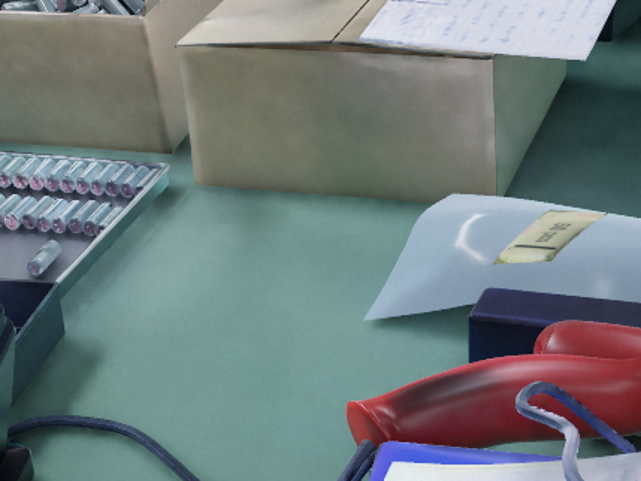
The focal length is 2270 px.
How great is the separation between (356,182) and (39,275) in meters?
0.286

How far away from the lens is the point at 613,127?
6.667 feet

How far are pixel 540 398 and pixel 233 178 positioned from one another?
562 mm

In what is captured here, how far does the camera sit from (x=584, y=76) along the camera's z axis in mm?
2158

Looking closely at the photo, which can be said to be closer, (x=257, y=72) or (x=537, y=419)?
(x=537, y=419)

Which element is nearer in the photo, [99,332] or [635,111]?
[99,332]

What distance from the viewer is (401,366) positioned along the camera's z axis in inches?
63.56

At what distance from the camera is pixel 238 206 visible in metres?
1.895

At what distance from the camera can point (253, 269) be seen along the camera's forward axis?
1.778 m

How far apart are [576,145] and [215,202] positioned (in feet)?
1.080

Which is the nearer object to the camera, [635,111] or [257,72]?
[257,72]

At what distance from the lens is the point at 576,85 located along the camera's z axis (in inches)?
84.09

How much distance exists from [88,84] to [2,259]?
0.822 feet

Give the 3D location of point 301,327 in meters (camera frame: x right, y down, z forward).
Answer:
(-0.014, 0.065, 1.679)

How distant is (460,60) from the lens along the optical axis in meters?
1.829

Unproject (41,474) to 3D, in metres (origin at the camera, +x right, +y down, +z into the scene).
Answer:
(-0.183, 0.153, 1.493)

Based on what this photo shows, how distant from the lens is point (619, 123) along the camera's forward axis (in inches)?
80.39
